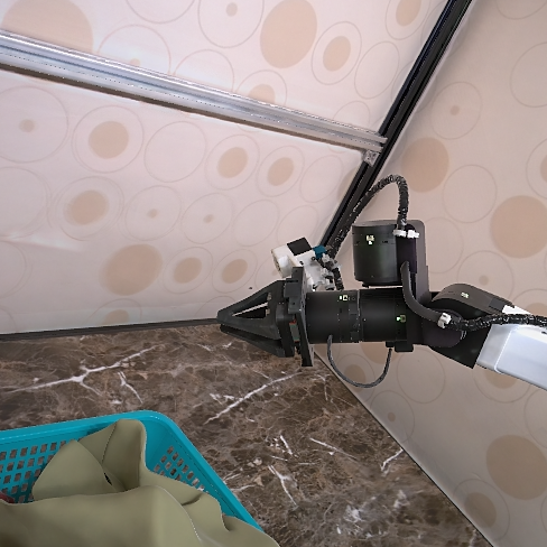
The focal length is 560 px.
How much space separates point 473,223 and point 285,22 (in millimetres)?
473

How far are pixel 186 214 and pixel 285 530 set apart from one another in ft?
1.68

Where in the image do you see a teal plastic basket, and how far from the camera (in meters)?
(165, 433), 0.685 meters

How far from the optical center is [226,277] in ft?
3.63

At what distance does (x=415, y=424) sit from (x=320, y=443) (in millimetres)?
249

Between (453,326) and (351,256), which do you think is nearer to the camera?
(453,326)

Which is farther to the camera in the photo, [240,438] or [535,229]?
[535,229]

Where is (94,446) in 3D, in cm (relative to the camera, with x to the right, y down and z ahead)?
(-19.3, 18.7, 60.9)

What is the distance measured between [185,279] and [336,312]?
20.53 inches

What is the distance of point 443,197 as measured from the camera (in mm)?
1034

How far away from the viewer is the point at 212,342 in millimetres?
1041

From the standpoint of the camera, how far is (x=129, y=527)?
43.4 centimetres

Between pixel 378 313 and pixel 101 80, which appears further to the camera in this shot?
pixel 101 80

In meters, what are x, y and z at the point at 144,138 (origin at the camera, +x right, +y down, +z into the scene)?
(-0.188, -0.197, 0.813)

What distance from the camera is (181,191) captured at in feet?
2.99

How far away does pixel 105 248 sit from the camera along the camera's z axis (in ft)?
2.93

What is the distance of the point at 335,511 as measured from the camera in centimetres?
81.3

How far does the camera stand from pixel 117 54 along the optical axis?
71.6cm
